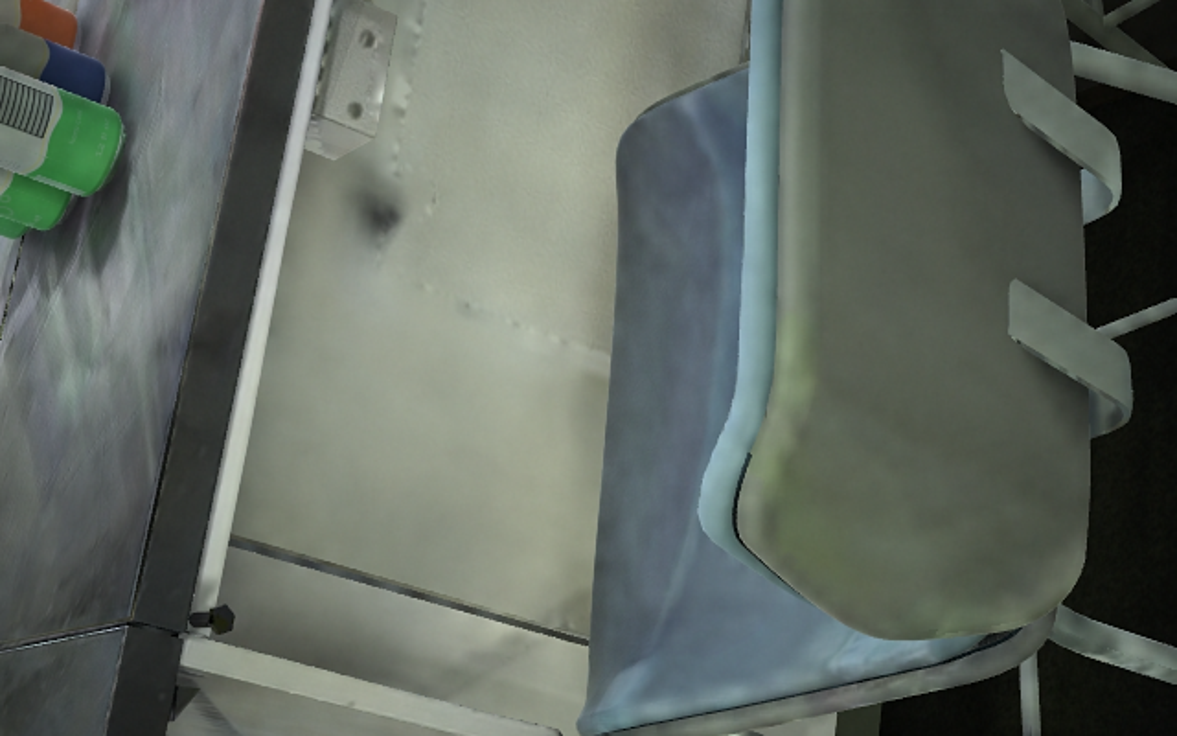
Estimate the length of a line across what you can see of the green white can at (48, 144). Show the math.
Physical size ≈ 6.6 cm
Opposite edges: (35, 180), (69, 92)
Apparent size = √((69 - 35)² + (180 - 92)²) = 94 px
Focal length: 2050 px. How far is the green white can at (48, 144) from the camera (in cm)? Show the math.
Distance = focal length · physical size / apparent size = 2050 · 6.6 / 94 = 143.9 cm
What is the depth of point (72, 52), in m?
1.49
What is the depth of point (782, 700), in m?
1.22
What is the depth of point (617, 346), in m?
1.54
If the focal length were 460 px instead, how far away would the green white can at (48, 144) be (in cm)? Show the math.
Distance = focal length · physical size / apparent size = 460 · 6.6 / 94 = 32.3 cm
